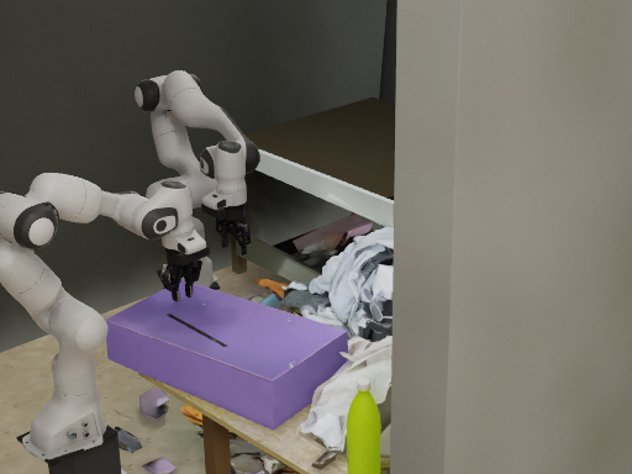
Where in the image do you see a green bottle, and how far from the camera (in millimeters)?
(361,447), 2789 millimeters

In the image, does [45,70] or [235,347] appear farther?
[45,70]

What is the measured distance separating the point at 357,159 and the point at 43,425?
243.2 cm

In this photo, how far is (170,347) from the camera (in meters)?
3.237

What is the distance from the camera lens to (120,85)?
16.298 feet

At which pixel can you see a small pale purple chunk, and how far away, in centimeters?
[159, 404], 443.4 centimeters

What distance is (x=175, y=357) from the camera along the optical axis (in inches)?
127.46

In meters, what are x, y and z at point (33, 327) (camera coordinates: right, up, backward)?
(-1.229, -0.395, -5.039)

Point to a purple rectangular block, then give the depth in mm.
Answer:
[177,353], 3229 mm

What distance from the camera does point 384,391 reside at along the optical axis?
2.992m

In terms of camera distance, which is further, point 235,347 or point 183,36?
point 183,36

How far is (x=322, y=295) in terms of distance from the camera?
3.669m

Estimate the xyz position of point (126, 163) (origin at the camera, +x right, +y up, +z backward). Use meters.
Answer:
(-0.837, 0.325, -5.110)

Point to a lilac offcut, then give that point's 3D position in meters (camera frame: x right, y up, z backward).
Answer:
(152, 467), at (-0.589, -0.829, -4.164)

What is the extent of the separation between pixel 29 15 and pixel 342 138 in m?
1.538

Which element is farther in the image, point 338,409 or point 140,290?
point 140,290

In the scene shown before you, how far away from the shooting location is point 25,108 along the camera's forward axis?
15.399ft

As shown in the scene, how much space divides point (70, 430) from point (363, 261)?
98.4 centimetres

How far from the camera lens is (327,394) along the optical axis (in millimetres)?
3101

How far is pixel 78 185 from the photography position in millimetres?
2813

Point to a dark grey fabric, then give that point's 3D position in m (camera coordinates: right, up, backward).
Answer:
(303, 300), at (-0.041, -0.202, -3.682)

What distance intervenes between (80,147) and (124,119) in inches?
9.32
